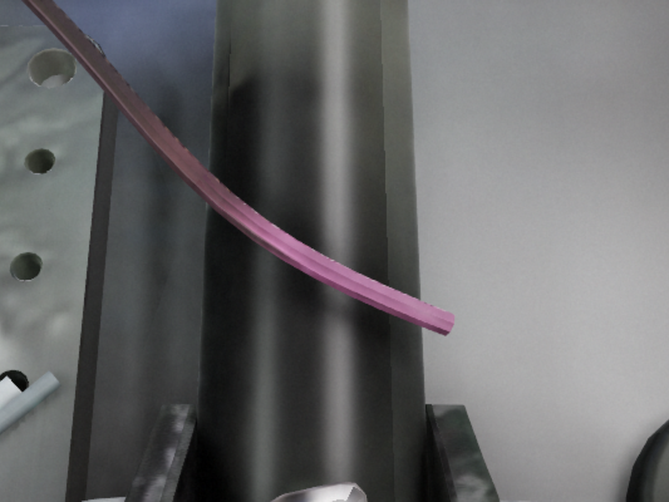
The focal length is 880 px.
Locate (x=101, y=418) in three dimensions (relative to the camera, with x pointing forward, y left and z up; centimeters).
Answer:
(18.2, 4.8, -3.5)

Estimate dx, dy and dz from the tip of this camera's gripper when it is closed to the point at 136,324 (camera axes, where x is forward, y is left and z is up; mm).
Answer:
(33, 39, 20)

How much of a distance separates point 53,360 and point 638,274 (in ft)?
0.428

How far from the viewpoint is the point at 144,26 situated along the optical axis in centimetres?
22.9

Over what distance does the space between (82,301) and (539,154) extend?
0.377ft

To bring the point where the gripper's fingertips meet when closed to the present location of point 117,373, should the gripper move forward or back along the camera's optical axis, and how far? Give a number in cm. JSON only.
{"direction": "forward", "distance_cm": 2.8}

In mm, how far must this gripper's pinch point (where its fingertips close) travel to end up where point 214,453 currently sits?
26

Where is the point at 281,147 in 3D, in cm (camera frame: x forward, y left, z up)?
(14.8, 0.9, 1.7)

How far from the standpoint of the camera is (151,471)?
0.430 ft

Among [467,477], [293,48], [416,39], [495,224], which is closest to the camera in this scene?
[467,477]

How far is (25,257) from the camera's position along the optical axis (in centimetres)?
18.1

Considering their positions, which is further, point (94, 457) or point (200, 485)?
point (94, 457)

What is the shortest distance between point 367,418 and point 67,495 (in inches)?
2.41

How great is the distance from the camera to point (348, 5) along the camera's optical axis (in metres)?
0.158

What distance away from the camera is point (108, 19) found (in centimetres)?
22.9

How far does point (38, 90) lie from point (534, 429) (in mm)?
132

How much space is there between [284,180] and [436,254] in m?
0.068

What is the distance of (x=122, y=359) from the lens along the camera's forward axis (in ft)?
0.616

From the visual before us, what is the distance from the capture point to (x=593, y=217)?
0.696ft

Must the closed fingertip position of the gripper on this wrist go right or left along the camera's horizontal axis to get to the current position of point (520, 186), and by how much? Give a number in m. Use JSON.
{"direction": "right", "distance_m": 0.049}

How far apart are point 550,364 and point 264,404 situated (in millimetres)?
83

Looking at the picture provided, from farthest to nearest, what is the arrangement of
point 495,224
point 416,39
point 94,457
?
point 416,39, point 495,224, point 94,457

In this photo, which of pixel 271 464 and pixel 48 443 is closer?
pixel 271 464

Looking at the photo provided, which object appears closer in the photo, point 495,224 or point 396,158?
point 396,158

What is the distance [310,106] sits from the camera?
0.492ft

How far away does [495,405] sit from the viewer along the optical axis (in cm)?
18.9

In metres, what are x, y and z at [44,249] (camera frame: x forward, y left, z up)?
(0.180, 0.060, 0.000)
